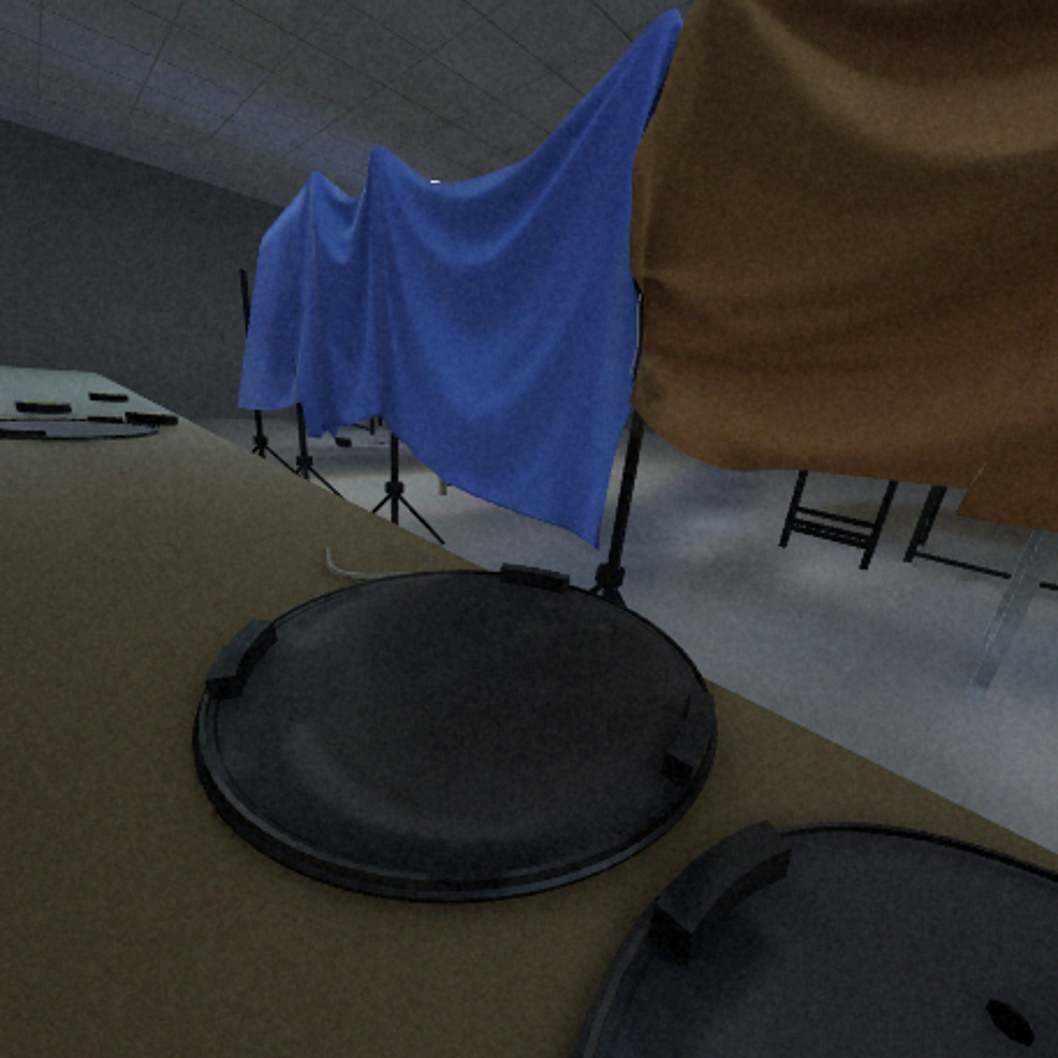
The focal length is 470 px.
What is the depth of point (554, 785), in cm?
14.8
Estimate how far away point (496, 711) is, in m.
0.178
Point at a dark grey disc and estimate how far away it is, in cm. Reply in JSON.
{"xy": [605, 723], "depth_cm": 17.8}
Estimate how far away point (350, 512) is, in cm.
41.5
